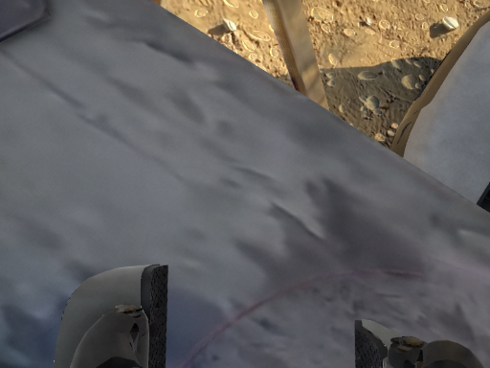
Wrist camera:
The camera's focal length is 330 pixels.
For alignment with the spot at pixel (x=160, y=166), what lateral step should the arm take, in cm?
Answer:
Left: 6.0 cm
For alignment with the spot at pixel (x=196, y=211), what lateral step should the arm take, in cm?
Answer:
Left: 3.5 cm
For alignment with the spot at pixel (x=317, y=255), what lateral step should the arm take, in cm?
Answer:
Right: 3.9 cm
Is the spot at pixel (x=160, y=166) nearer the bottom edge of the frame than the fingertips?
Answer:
No
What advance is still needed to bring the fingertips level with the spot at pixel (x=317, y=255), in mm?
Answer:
72 mm
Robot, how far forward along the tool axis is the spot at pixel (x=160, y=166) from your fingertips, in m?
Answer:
0.079 m
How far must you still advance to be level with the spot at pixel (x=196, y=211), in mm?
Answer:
76 mm
